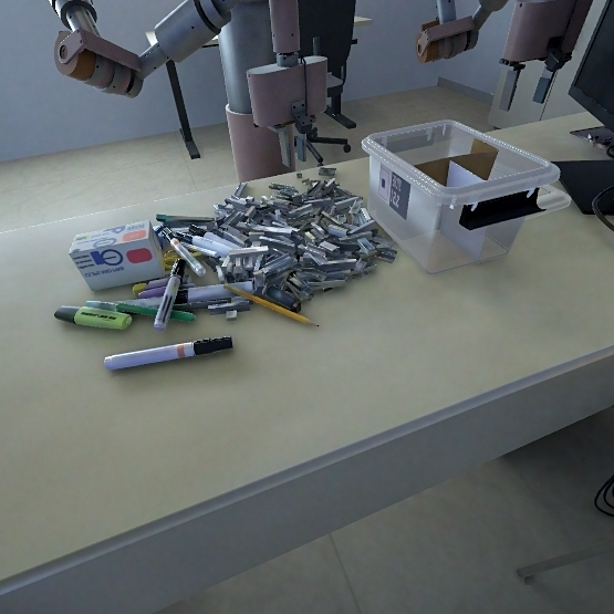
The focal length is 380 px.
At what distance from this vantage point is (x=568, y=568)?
92.0 cm

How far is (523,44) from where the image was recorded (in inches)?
25.34

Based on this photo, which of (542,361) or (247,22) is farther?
(247,22)

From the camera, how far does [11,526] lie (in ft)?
1.056

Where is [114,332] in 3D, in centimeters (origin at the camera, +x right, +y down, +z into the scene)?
(-24.9, 3.3, 48.2)

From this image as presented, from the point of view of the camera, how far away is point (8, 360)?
0.455 meters

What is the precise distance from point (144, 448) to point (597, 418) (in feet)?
4.401

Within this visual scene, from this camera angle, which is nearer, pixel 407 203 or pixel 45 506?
pixel 45 506

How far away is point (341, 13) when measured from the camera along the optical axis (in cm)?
201.5

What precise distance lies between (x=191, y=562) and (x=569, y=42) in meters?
1.050

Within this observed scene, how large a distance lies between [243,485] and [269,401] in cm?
8.7

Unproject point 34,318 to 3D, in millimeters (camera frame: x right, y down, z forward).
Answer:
(-372, 15, 507)

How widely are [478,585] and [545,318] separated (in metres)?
0.766

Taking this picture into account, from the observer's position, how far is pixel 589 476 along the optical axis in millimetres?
1066

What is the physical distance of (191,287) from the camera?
526 millimetres

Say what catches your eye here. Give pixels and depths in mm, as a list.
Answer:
- clear plastic box (462, 219): 463 mm
- white printed carton (122, 252): 513 mm
- marker (196, 294): 508 mm

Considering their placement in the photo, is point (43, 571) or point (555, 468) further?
point (555, 468)

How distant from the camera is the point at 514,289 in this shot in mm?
512
